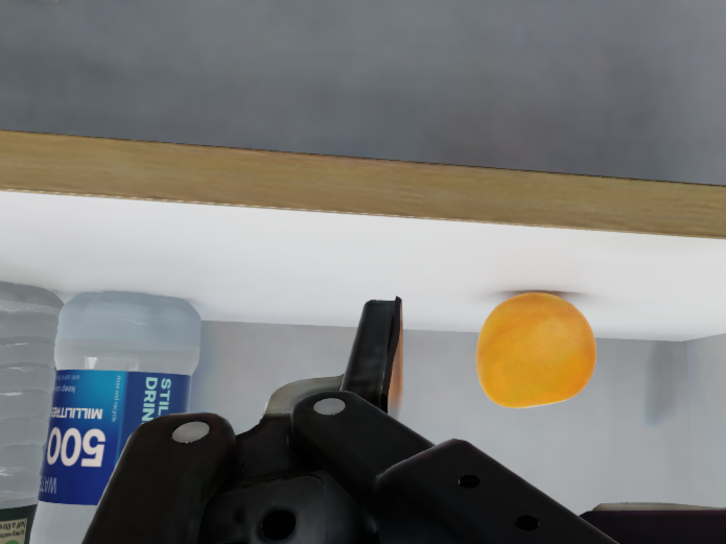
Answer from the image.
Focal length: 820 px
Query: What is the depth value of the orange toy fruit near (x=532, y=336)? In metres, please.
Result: Somewhere near 0.347 metres.
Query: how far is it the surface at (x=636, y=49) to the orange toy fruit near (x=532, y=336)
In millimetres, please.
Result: It's about 370 millimetres.
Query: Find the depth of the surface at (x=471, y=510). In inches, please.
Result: 3.5 inches from the camera.
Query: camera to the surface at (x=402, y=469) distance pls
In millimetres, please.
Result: The surface at (x=402, y=469) sits about 96 millimetres away.
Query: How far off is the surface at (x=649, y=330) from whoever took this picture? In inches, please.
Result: Roughly 19.9 inches.
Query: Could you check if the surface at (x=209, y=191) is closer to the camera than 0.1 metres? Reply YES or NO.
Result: NO
